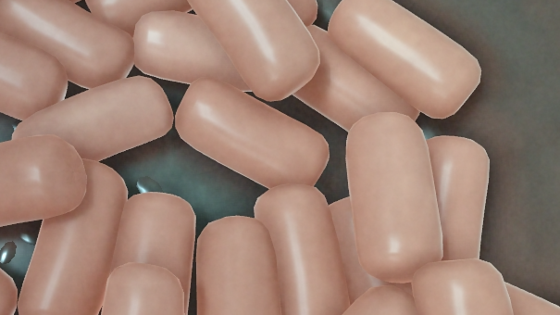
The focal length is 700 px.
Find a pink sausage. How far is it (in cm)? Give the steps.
Pixel: (400, 54)
Edge pixels: (338, 4), (467, 98)
Size in the image = √((467 - 338)² + (98 - 4)²) = 160 px
True size ≈ 3.8 cm
Depth = focal length · true size / size in the image = 700 · 3.8 / 160 = 16.6 cm
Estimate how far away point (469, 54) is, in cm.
16.9
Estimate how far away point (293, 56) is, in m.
0.16
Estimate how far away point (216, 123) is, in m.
0.17
